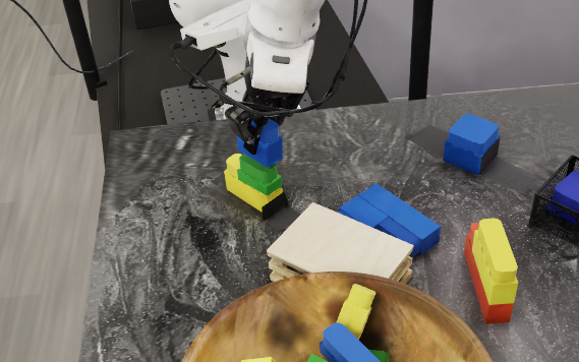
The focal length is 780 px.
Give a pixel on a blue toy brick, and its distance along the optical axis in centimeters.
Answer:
[470, 133], 119.1 centimeters

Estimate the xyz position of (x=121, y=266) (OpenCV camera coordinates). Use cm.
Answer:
(-23.8, 12.2, 110.4)

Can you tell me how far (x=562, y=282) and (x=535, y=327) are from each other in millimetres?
91

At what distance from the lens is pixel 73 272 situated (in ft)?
7.982

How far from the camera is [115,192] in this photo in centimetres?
122.4

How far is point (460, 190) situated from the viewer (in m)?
1.183

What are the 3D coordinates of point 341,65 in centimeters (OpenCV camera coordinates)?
(6.6, -14.8, 99.4)

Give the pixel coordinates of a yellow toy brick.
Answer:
[502, 268]

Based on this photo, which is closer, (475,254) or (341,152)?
(475,254)

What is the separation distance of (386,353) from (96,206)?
1.897 m

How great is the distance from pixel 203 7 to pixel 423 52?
16.71 inches

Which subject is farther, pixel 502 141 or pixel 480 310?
pixel 502 141

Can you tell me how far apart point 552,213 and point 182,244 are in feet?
1.723

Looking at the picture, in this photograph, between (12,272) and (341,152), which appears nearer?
(341,152)

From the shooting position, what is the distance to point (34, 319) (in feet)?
7.538

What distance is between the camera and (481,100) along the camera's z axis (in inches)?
53.22

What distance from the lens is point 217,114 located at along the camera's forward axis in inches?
57.84

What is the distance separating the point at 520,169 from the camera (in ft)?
3.973

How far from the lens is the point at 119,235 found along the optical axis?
1.152 meters
